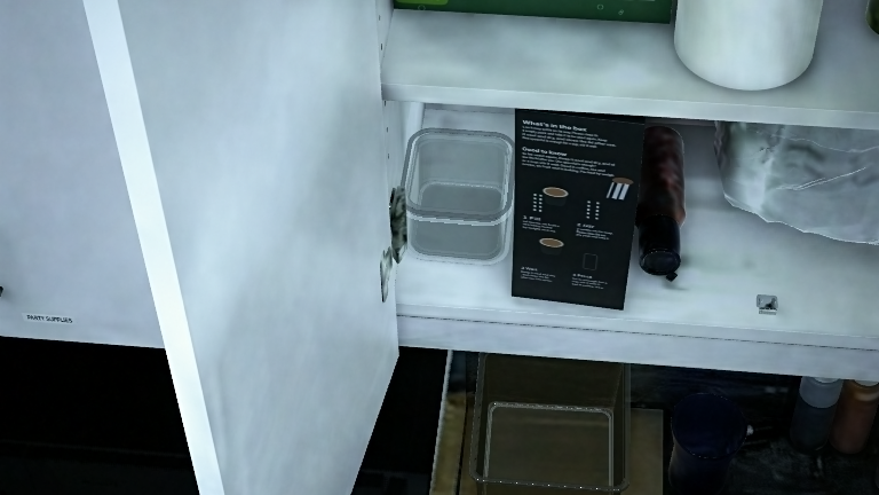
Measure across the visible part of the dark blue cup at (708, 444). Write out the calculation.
True size ≈ 7.9 cm
Opposite edges: (674, 443), (741, 446)
Size in the image = sqrt((741 - 674)^2 + (446 - 443)^2) = 67 px
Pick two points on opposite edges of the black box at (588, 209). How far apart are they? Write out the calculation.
True size ≈ 10.9 cm
Opposite edges: (514, 205), (636, 213)
Size in the image = sqrt((636 - 514)^2 + (213 - 205)^2) = 122 px
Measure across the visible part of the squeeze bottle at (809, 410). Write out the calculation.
True size ≈ 4.8 cm
Opposite edges: (795, 407), (833, 417)
Size in the image = sqrt((833 - 795)^2 + (417 - 407)^2) = 39 px
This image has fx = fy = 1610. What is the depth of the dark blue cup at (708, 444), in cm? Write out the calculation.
Depth = focal length * true size / size in the image = 1610 * 7.9 / 67 = 189.8 cm
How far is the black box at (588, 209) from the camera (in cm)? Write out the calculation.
Depth = focal length * true size / size in the image = 1610 * 10.9 / 122 = 143.8 cm
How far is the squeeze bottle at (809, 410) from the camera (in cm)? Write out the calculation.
Depth = focal length * true size / size in the image = 1610 * 4.8 / 39 = 198.2 cm
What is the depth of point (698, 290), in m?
1.55
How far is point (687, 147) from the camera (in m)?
1.68
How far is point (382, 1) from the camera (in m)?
1.35
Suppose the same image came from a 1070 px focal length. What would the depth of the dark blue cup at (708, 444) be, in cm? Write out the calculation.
Depth = focal length * true size / size in the image = 1070 * 7.9 / 67 = 126.2 cm
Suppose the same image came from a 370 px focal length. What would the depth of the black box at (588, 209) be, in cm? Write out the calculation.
Depth = focal length * true size / size in the image = 370 * 10.9 / 122 = 33.1 cm
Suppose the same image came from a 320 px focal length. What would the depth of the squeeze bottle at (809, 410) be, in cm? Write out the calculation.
Depth = focal length * true size / size in the image = 320 * 4.8 / 39 = 39.4 cm
